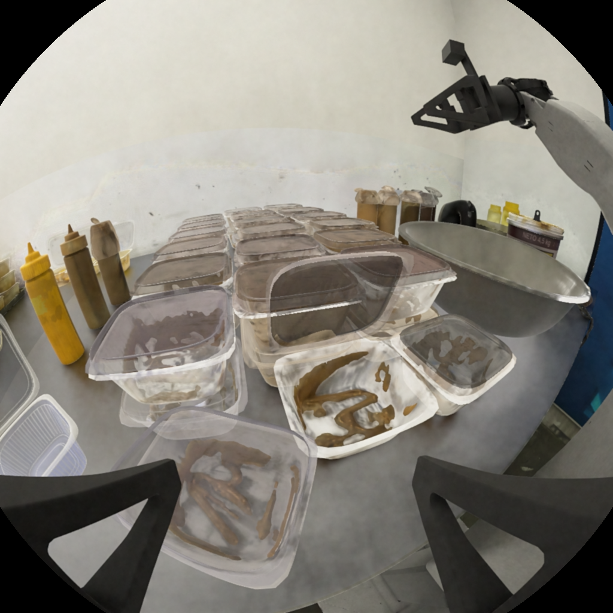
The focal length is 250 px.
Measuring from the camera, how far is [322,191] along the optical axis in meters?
0.98

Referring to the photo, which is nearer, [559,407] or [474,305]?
[474,305]

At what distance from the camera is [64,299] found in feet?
1.64

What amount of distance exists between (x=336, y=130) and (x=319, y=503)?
3.752ft

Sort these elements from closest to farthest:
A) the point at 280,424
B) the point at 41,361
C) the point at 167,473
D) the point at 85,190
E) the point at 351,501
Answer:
the point at 167,473, the point at 351,501, the point at 280,424, the point at 41,361, the point at 85,190

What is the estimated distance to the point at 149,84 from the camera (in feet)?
1.69

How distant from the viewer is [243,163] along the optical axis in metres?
0.81

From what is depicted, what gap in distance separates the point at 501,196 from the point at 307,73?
3.901ft

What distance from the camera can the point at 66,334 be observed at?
0.27 m

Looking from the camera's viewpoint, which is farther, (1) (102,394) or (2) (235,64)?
(2) (235,64)

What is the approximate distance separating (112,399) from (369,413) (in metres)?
0.31

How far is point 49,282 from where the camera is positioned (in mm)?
237

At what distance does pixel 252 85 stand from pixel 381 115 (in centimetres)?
59.5

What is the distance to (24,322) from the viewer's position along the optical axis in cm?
38.8

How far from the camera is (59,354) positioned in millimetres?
268

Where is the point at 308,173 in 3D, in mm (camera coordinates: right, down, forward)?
(8, -536, 920)

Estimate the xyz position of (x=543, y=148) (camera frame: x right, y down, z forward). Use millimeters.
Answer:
(1195, -794, 679)
